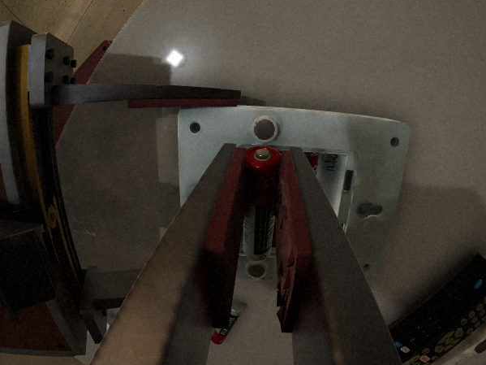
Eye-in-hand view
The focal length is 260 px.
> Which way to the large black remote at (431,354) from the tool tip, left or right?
right
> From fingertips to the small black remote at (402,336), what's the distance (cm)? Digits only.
17.8
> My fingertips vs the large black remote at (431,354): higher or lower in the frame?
higher
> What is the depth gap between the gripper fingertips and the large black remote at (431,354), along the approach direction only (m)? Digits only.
0.015
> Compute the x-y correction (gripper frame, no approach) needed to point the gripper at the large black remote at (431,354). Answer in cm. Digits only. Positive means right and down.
(15.2, 17.7)
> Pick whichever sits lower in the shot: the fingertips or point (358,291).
point (358,291)
